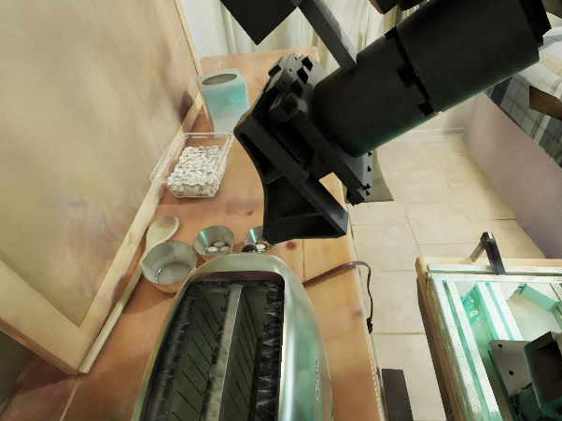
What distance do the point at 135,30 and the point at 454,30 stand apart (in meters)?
0.71

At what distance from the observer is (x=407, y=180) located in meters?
2.05

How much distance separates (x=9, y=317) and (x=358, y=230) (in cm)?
159.1

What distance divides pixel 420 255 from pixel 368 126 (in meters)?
1.59

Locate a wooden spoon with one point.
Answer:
(154,231)

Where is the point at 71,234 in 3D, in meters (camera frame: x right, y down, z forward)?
(-0.293, 0.034, 0.458)

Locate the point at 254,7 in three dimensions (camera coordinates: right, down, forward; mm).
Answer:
(-12, -91, 147)

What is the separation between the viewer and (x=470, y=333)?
0.54m

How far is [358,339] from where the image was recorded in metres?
0.45

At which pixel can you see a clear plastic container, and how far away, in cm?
(197, 184), 66.4 cm

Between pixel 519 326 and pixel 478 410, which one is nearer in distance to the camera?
pixel 478 410

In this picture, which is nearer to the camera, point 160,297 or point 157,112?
point 160,297

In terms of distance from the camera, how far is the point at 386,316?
4.611ft

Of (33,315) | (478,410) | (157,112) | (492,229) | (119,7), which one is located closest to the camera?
(33,315)

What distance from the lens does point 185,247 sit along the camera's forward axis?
55.2 cm

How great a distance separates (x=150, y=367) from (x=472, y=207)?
6.469ft

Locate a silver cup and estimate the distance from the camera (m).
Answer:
[177,260], 0.571 m

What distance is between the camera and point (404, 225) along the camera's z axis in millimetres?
1781

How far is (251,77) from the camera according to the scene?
3.928ft

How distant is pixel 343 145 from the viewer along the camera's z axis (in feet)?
0.67
